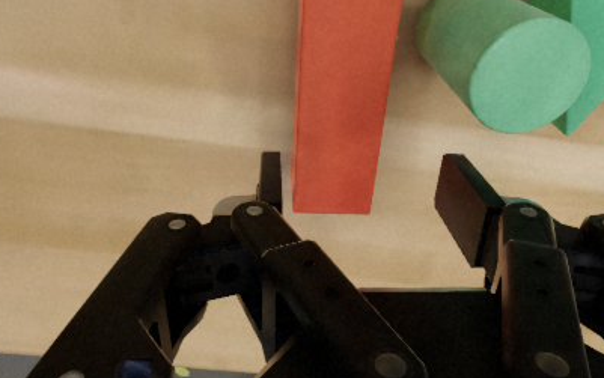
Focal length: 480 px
Taking depth into account, what's the distance between the green cylindrical block located at <535, 74> and the red rectangular block located at <333, 128>? [centimeters] Roughly is fine.
8 centimetres.

I want to know how far the green cylindrical block located at <535, 74> is from the camera. [centimeters] Roughly is fine.
16 centimetres.

Length of the straight line joining the surface at <246, 9> and the surface at <333, 50>? [centimeters] Roughly is fine.
5 centimetres.

Estimate the distance between the camera and the red rectangular block located at <333, 128>. [centimeters] Roughly is fine.
20 centimetres.

Please tell me whether the surface at <333, 50> or the surface at <454, 371> is farther from the camera.
The surface at <333, 50>.

